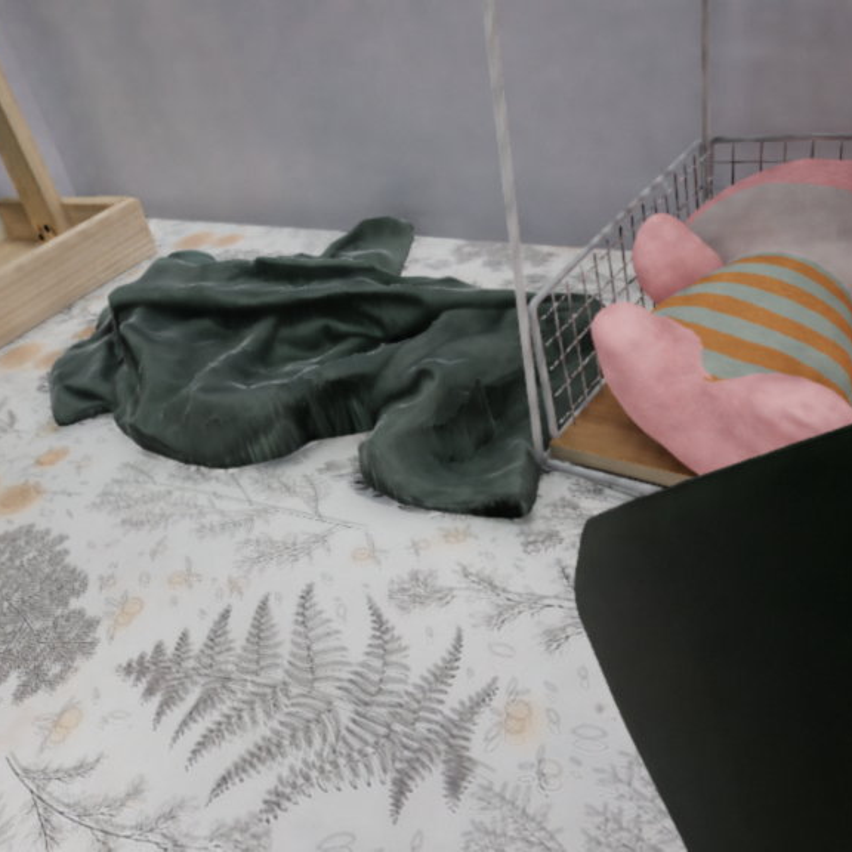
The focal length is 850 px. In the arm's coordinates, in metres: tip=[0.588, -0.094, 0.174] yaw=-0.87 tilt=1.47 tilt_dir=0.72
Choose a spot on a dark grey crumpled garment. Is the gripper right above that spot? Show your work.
Dark grey crumpled garment: pixel (426, 361)
Spot straight below the gripper: below the image
Offset right in the image: about 0.028 m
Offset up in the image: about 0.292 m
Image right, in the arm's axes = (cos(yaw), sin(yaw)) = (cos(-0.87), sin(-0.87)) = (0.645, -0.764)
Image up, in the arm's axes = (-sin(yaw), cos(yaw)) = (0.764, 0.645)
Move = offset right * image right + offset up * image up = 0.028 * (0.645, -0.764) + 0.292 * (0.764, 0.645) = (0.241, 0.167) m
Goal = tip + move = (0.588, -0.094) + (0.241, 0.167) = (0.829, 0.073) m
Length of the move = sqrt(0.241^2 + 0.167^2) = 0.293 m
Lined up (within 0.02 m)? 0.293 >= 0.02, so no
